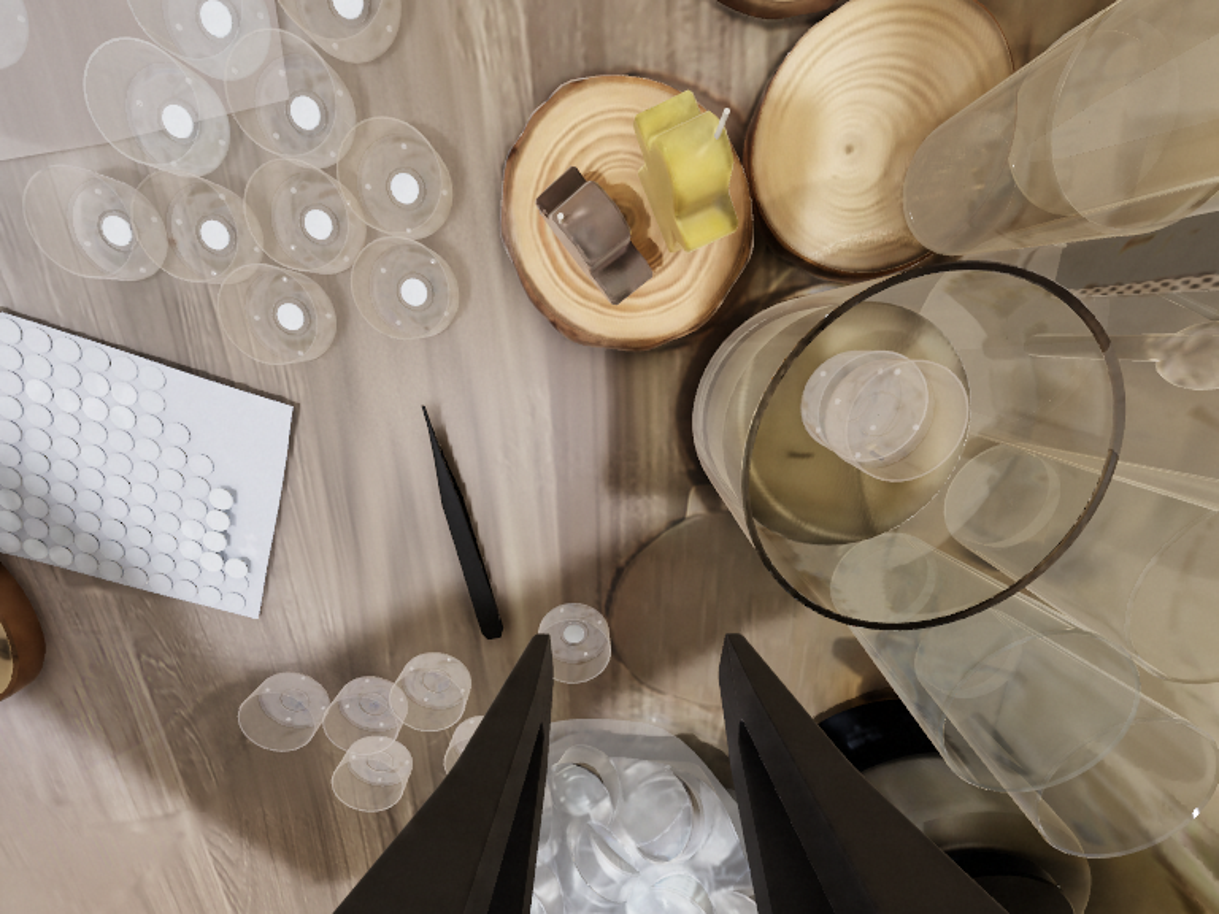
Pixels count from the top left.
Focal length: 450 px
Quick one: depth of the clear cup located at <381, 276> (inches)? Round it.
~7 in
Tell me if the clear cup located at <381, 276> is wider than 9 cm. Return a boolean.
False
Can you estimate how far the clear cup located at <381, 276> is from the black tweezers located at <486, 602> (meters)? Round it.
~0.15 m
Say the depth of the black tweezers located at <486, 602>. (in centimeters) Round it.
~22 cm
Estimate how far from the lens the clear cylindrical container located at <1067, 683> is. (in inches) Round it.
~7 in
